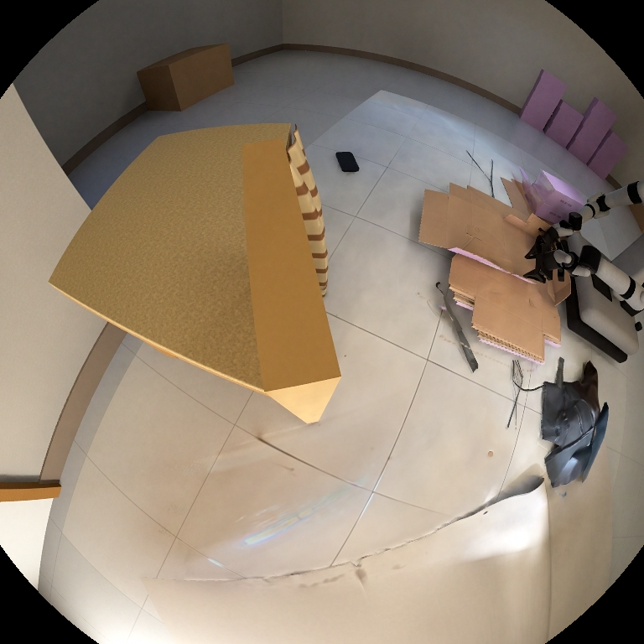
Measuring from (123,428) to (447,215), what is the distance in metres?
1.31

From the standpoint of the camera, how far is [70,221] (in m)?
0.40

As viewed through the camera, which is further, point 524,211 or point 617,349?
point 524,211

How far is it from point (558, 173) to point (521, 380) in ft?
6.65

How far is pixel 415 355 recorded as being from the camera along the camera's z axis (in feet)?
2.46

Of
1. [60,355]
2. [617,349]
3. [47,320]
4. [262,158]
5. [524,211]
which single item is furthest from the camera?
[524,211]

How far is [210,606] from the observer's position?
41.8 centimetres

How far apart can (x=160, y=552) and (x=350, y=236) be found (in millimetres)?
1204

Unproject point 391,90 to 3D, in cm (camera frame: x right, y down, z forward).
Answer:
(56.8, -189.6, 159.2)

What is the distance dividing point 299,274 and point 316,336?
0.03 metres

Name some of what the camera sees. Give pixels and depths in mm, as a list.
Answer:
- flattened cardboard box [501, 303]: 735 mm
- wooden board [303, 345]: 101 mm
- dark grey strip [471, 363]: 736 mm
- pink box [547, 191]: 923 mm

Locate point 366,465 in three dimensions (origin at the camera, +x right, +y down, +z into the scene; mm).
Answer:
(116, 373, 626)

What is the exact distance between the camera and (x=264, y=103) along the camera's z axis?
1.38 meters

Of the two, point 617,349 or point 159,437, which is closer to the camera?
point 159,437

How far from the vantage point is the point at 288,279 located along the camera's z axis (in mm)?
112

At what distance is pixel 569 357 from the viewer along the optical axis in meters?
0.76

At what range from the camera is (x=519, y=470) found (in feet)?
1.99

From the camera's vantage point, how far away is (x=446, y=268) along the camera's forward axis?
87.4 cm
